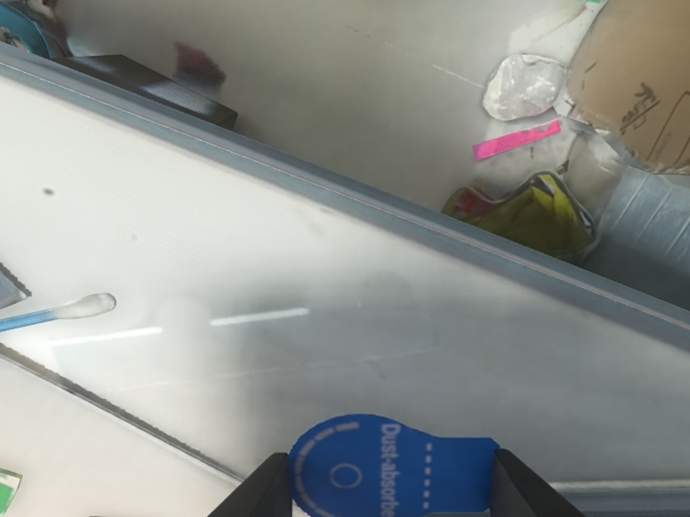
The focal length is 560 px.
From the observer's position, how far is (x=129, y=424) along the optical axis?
0.500 feet

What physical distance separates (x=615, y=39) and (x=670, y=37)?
118 millimetres

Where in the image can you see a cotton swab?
[71, 307]

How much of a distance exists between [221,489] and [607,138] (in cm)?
69.4

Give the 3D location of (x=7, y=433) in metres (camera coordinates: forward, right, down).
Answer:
(0.155, -0.089, 0.047)

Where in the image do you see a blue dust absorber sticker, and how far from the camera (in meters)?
(333, 457), 0.108 meters

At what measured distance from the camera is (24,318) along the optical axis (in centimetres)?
14.2

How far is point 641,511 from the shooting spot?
0.476 ft

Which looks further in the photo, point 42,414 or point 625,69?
point 625,69

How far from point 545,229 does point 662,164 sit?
0.308 metres

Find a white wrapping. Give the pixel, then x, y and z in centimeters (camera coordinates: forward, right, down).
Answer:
[521,76], at (85.0, 27.1, -27.8)

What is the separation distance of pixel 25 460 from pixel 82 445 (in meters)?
0.017

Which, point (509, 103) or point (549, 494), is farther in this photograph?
point (509, 103)

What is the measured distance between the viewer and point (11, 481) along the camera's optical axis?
157mm

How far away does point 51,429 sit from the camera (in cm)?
15.4

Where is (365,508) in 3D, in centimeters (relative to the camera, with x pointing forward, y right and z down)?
(11.3, 0.4, 5.1)

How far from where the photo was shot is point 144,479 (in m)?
0.160

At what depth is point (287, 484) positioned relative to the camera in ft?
0.355

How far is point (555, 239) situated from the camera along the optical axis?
886 millimetres
